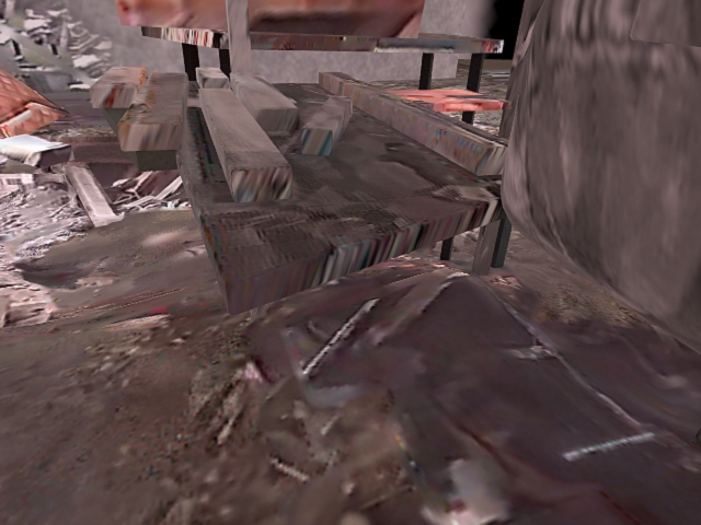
Operator: Under 23 centimeters from the camera, the sawn batten @ (238,132)?
Robot: no
Operator: camera distance: point (539,73) less than point (698,281)?
Robot: no
Operator: What's the straight distance from point (685,179) over to the sawn batten @ (238,132)? Roughly is fine.
Robot: 34 centimeters
